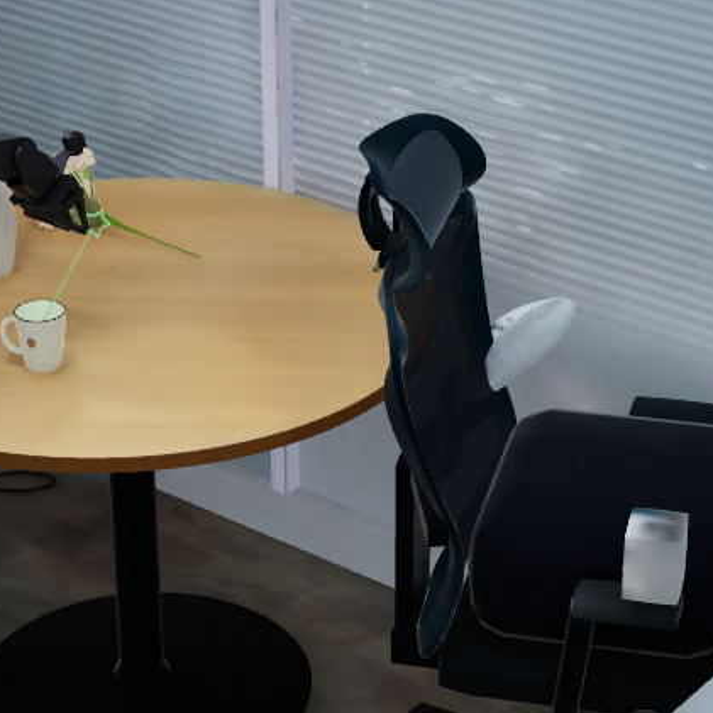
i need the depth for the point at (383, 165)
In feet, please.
11.7 ft
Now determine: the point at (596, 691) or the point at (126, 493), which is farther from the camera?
The point at (126, 493)
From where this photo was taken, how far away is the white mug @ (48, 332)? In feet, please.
12.5 ft
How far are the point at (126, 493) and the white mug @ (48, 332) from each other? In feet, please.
1.5 ft
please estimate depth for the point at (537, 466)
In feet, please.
12.3 ft
